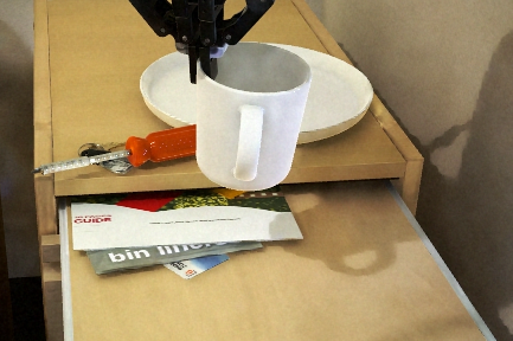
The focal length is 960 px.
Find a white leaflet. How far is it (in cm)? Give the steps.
Position in the image: (165, 227)
Opposite edges: (72, 224), (291, 212)
Apparent size = √((291 − 72)² + (224 − 212)²) = 219 px
Real size ≈ 21.2 cm
Distance = focal length × real size ÷ apparent size = 960 × 21.2 ÷ 219 = 92.9 cm
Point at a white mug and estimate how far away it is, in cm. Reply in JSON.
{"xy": [252, 130], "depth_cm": 70.8}
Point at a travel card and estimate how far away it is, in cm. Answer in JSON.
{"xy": [190, 265], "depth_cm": 86.1}
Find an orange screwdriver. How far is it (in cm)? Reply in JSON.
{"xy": [140, 150], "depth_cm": 93.4}
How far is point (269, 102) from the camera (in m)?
0.734
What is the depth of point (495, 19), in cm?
101.9
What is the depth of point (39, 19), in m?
1.310
